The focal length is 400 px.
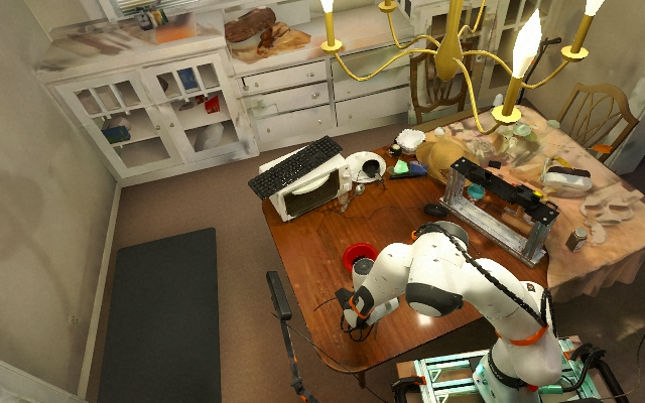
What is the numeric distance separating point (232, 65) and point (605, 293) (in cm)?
268.7

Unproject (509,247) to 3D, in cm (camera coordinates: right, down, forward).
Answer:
(75.9, 18.6, 161.3)

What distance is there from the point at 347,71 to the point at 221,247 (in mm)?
2049

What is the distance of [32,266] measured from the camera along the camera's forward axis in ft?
6.767

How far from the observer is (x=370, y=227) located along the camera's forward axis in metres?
1.800

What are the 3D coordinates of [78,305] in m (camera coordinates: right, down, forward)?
(-1.455, 0.621, 2.365)

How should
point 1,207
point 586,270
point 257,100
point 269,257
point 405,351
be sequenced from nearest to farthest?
point 405,351, point 586,270, point 1,207, point 269,257, point 257,100

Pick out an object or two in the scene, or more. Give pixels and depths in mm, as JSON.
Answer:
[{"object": "black keyboard", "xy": [295, 170], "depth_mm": 1768}, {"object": "red bowl", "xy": [350, 256], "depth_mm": 1683}, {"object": "white toaster oven", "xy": [284, 203], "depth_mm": 1777}]

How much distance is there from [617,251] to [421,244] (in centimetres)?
118.4

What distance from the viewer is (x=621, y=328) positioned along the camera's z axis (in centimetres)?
213.0

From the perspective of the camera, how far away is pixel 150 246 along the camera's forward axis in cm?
282.5

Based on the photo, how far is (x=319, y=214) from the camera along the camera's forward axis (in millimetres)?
1880

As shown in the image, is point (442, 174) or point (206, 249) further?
point (206, 249)

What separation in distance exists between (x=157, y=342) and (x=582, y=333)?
2.383m

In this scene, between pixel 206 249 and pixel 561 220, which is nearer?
pixel 561 220

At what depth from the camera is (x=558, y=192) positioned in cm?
180.7

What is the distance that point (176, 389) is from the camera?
7.100ft

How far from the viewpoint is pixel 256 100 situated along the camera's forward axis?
2.931 meters
